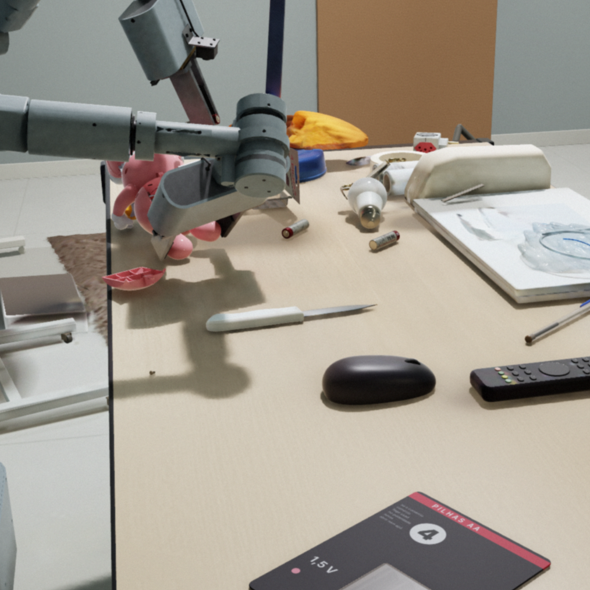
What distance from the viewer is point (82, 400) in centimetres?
254.5

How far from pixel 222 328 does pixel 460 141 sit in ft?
3.06

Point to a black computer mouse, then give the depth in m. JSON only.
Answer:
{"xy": [380, 370], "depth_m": 0.946}

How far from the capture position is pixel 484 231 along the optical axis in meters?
1.34

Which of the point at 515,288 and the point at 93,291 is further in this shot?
the point at 93,291

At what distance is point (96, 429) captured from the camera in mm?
2493

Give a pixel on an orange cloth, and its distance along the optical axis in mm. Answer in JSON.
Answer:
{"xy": [334, 134], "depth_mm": 1706}

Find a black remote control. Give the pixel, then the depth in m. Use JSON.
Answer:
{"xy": [515, 379], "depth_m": 0.950}

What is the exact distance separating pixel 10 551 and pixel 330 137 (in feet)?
2.68

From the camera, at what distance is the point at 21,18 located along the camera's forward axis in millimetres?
1430

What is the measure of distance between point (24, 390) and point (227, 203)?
5.431 feet

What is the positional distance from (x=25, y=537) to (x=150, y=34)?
3.935ft

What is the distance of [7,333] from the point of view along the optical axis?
2881mm

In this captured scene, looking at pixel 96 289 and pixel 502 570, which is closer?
pixel 502 570

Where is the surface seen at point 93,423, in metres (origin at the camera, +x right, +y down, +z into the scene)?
(-0.482, 0.308, 2.521)

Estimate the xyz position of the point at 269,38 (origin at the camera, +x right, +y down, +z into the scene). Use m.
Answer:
(-0.042, -0.420, 1.717)

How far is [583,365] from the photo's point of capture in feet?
3.20

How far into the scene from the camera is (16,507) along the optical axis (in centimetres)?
218.7

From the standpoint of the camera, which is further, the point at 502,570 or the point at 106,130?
the point at 106,130

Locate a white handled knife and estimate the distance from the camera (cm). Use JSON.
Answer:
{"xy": [283, 314], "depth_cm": 111.8}

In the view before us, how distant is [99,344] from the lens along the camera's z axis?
9.684 ft
